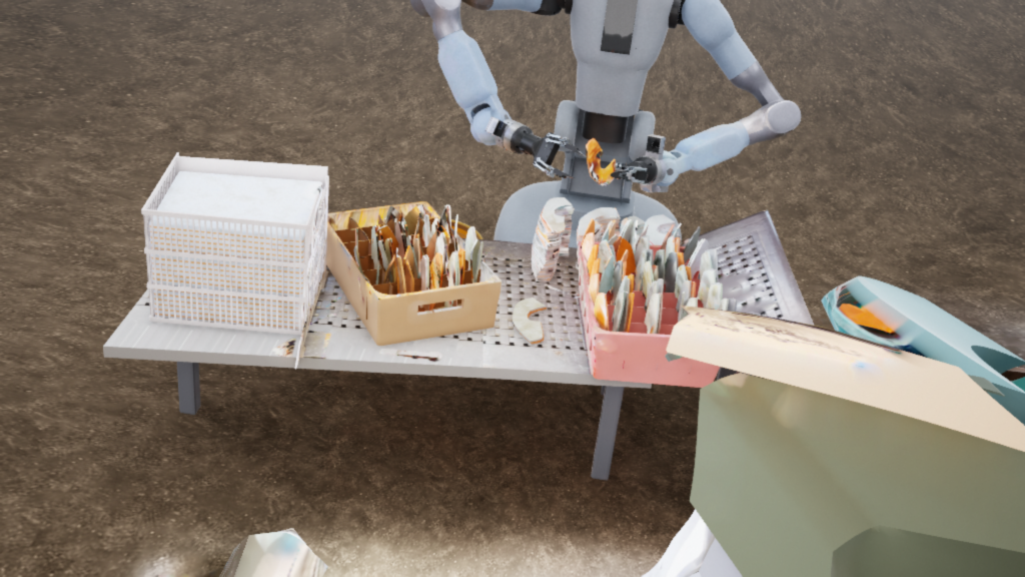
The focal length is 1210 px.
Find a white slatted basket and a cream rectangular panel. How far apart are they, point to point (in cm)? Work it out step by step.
White slatted basket: at (152, 199), depth ≈ 269.7 cm
Cream rectangular panel: at (814, 356), depth ≈ 242.9 cm
Offset across the image ≈ 144.7 cm
Depth offset = 269.7 - 242.9 = 26.8 cm
Straight-line distance = √(offset across the image² + depth offset²) = √(144.7² + 26.8²) = 147.2 cm
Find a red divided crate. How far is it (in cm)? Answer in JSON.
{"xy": [648, 316], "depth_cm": 272.8}
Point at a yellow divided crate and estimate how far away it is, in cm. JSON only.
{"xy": [448, 293], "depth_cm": 278.3}
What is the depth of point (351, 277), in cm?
288.1
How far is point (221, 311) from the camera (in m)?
2.769
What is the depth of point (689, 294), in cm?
274.7
